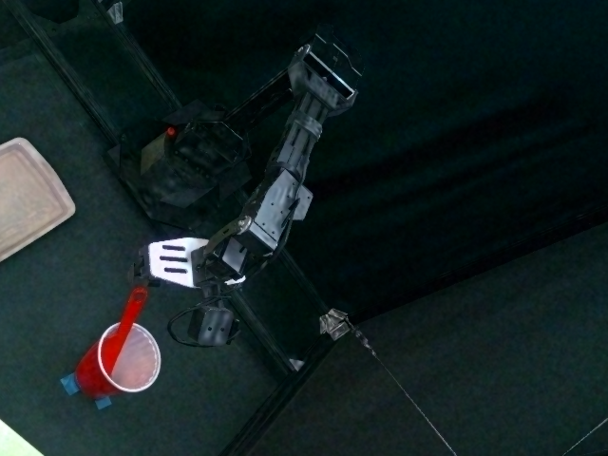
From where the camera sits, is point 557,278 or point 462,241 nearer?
point 557,278

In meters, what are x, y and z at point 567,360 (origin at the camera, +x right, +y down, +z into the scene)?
(0.305, 0.153, 0.978)

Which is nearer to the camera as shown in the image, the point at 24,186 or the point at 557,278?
the point at 557,278

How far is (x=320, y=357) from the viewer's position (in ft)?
5.337

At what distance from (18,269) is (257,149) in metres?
0.528

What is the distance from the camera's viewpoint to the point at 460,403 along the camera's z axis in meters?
1.057

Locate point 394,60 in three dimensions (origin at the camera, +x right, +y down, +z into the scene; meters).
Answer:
(0.153, -0.283, 1.429)

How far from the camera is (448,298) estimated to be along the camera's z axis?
1.438 metres

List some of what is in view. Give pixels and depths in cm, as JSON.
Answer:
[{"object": "red cup", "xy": [141, 363], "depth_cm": 127.0}]

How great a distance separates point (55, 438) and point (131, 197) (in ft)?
1.375

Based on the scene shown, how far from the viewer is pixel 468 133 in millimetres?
1329

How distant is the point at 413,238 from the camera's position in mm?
1482

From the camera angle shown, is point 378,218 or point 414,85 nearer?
point 414,85

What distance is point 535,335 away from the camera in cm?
109.2

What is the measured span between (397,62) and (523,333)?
0.533 meters

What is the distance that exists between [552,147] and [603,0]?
0.226 metres

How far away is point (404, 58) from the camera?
4.579 ft

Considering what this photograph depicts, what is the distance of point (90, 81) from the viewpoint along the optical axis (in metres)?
1.502
